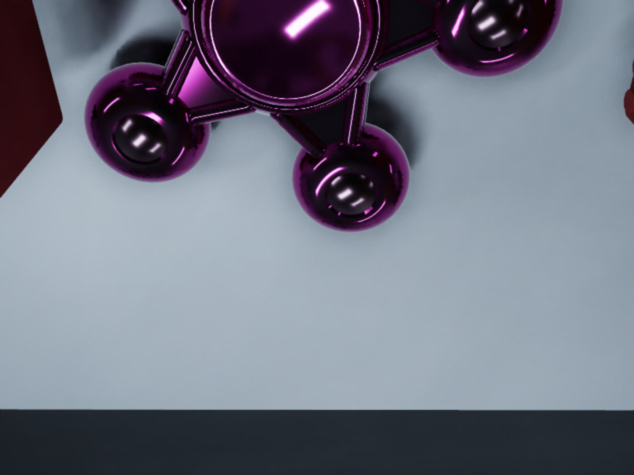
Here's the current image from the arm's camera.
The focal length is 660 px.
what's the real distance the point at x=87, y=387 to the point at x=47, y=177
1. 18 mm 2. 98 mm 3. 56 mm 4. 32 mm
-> 3
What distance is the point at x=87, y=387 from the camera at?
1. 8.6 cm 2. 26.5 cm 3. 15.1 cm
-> 3
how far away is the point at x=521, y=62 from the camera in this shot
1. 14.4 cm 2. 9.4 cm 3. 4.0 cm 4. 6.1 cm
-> 2
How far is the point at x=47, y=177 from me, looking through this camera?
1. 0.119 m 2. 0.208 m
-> 1
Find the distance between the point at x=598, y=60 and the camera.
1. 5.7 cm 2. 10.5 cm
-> 2
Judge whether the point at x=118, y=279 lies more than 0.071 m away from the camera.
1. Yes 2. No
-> 1
